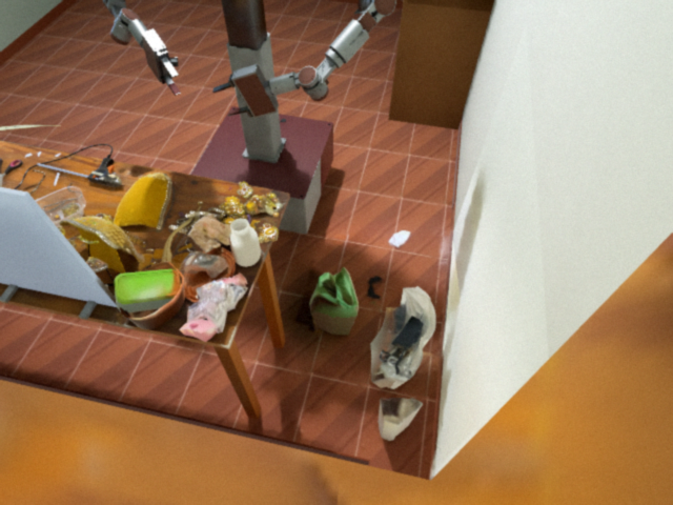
the off-white paper bag seen at <401, 415> / the curved yellow shell seen at <148, 187> distance (feet) = 3.6
the white board seen at <40, 266> / the green bag seen at <339, 295> distance (feet) = 3.5
the white bottle seen at <244, 254> / the spot at pixel <157, 298> distance (feet) = 0.8
the spot at pixel <532, 15> / the spot at pixel <392, 5> distance (feet) = 1.4
the spot at pixel <561, 255> / the spot at pixel <127, 406> distance (feet) = 5.5
the spot at pixel <346, 332> / the spot at pixel <37, 209> distance (feet) = 4.5
